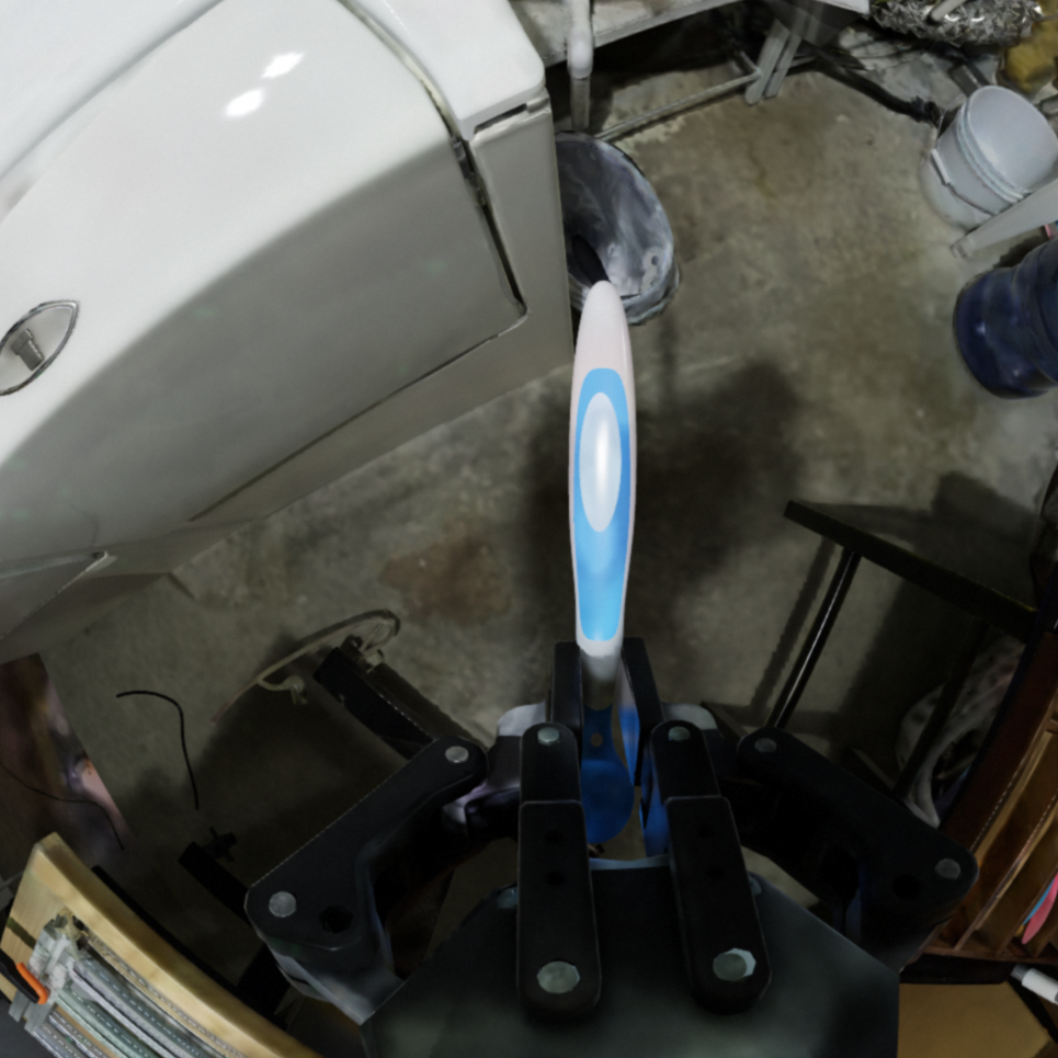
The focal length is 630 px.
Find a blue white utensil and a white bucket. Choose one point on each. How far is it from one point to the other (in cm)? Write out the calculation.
Blue white utensil: pixel (600, 366), depth ≈ 15.0 cm
White bucket: pixel (1013, 152), depth ≈ 92.0 cm
Difference across the image ≈ 119.6 cm
Depth difference = 92.0 − 15.0 = 77.0 cm
Distance = √(difference across the image² + depth difference²) = √(119.6² + 77.0²) = 142.2 cm
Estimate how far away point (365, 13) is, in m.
0.253
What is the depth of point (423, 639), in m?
1.143
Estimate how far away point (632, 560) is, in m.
1.117
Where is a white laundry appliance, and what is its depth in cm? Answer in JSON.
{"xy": [212, 179], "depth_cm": 26.9}
